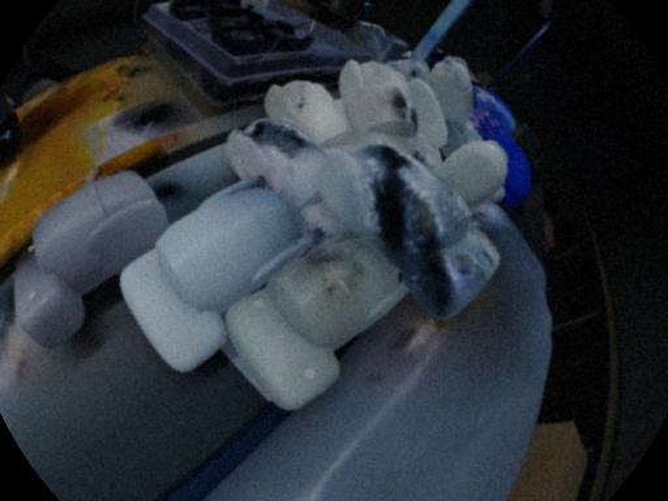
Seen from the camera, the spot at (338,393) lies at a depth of 17.7 cm.
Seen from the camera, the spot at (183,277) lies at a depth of 15.7 cm.
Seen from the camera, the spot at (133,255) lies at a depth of 17.6 cm.
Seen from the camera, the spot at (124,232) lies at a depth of 15.9 cm.
